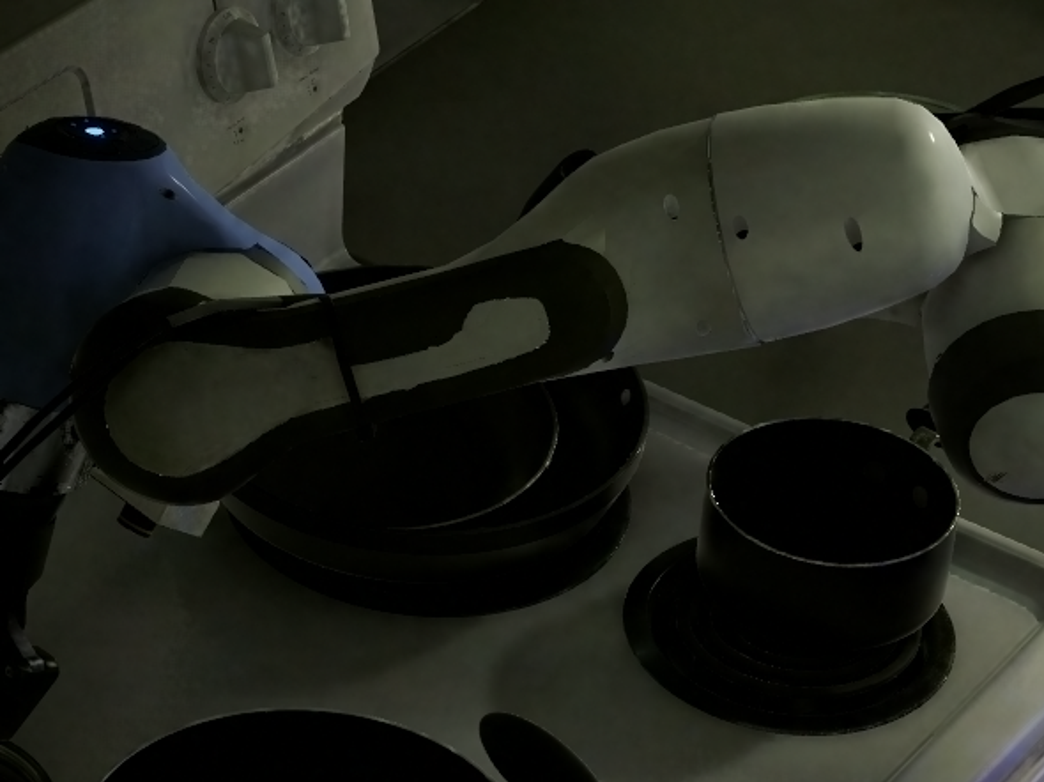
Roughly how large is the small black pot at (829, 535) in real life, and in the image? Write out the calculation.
Real size ≈ 15.0 cm
Opposite edges: (697, 547), (958, 519)
Size in pixels = sqrt((958 - 697)^2 + (547 - 519)^2) = 262 px
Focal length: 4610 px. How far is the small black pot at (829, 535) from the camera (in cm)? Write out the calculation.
Depth = focal length * real size / size in pixels = 4610 * 15.0 / 262 = 263.9 cm
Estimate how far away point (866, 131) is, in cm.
213.4
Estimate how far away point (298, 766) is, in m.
2.34
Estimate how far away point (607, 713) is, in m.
2.53
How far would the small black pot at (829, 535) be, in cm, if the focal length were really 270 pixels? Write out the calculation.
Depth = focal length * real size / size in pixels = 270 * 15.0 / 262 = 15.5 cm
